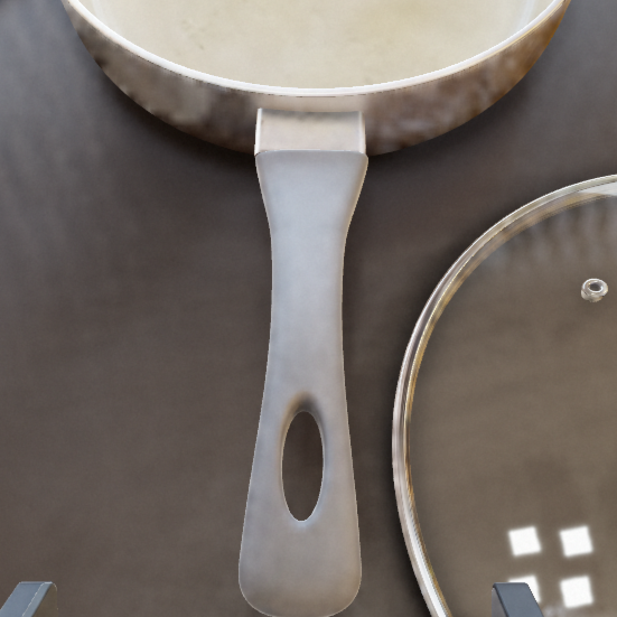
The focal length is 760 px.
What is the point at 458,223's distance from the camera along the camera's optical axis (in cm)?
35.0

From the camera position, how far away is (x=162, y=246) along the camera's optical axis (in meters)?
0.345

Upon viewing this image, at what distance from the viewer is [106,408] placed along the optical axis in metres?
0.312

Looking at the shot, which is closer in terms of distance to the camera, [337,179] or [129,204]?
[337,179]

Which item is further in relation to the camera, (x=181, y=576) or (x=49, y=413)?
(x=49, y=413)

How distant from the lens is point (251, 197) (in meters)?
0.357

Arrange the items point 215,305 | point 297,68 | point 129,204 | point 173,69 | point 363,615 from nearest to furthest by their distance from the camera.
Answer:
point 363,615 < point 173,69 < point 215,305 < point 129,204 < point 297,68

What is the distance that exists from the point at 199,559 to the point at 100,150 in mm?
200

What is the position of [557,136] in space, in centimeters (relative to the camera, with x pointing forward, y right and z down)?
(37.2, 12.4, -8.6)

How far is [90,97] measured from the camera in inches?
15.13

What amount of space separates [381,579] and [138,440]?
4.24 inches

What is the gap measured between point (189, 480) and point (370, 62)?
22.8 centimetres

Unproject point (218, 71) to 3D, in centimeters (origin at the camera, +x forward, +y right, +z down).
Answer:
(38.6, -4.7, -12.3)

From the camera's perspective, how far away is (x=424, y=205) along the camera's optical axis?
354mm

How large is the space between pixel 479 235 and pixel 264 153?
4.44 inches

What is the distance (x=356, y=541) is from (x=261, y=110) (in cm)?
17.9

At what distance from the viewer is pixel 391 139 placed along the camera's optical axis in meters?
0.330

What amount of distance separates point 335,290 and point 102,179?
17.2 cm

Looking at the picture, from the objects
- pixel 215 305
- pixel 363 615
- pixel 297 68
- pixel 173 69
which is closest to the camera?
pixel 363 615

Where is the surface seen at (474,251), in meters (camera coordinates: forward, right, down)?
(0.327, 0.072, -0.025)

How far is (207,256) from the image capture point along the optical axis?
0.343m

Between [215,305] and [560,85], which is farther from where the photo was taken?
[560,85]

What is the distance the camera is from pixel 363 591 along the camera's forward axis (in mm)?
282
